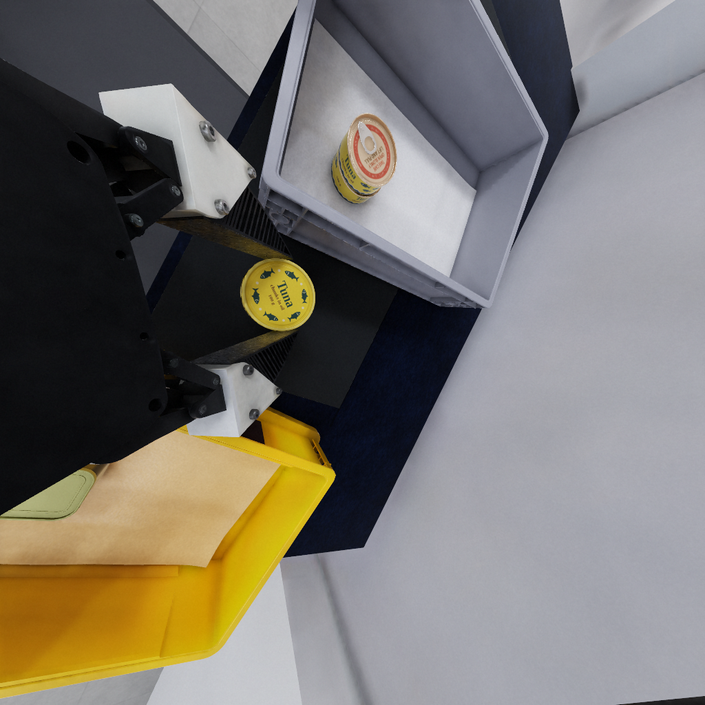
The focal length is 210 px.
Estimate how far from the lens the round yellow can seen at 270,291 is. About 8.1 in.
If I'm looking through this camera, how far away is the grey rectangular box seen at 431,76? About 12.1 in.
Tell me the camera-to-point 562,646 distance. About 11.9 in.
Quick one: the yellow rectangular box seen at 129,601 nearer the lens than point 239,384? No.
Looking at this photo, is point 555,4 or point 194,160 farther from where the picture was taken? Point 555,4.
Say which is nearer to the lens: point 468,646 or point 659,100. Point 468,646.
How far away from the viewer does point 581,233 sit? About 18.9 in.
